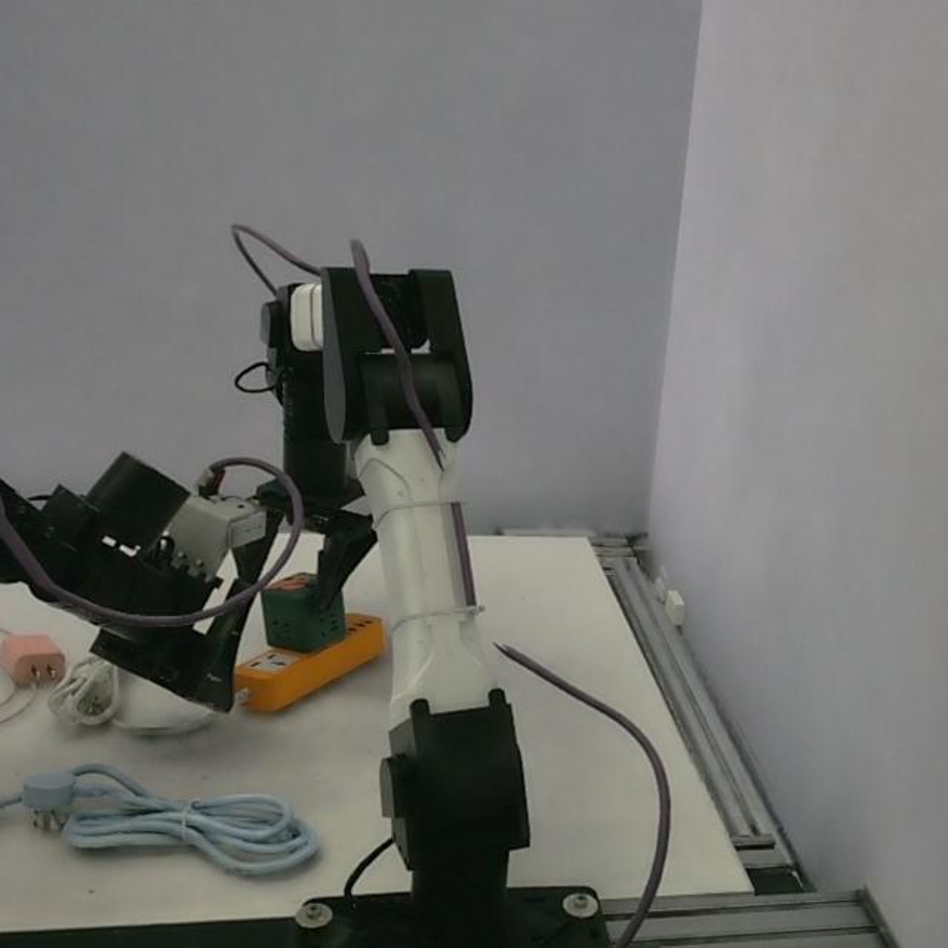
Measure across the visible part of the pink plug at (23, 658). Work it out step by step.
Actual span ≈ 5.7 cm
Edges: (0, 660), (65, 656)
Span in pixels = √((65 - 0)² + (660 - 656)²) = 65 px
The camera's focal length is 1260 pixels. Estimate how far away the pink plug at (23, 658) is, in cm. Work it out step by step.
Distance = focal length · actual span / span in pixels = 1260 · 5.7 / 65 = 110.5 cm
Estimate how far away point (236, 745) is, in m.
1.058
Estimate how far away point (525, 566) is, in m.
1.480
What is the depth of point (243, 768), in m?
1.028
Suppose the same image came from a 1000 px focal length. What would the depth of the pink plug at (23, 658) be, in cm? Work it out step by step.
Distance = focal length · actual span / span in pixels = 1000 · 5.7 / 65 = 87.7 cm
